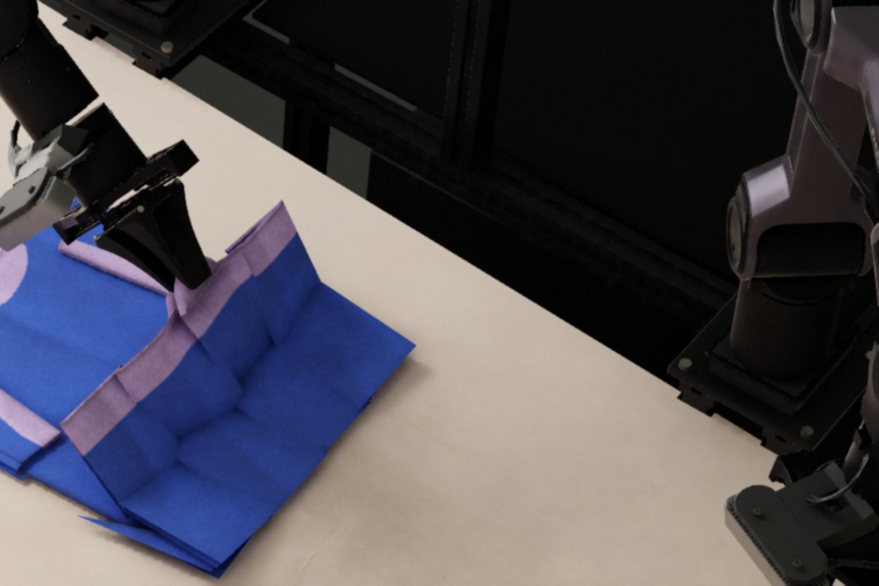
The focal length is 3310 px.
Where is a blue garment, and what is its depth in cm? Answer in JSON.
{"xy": [227, 410], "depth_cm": 238.4}
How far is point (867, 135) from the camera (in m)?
2.657
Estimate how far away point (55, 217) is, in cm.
226.2
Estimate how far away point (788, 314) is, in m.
2.340
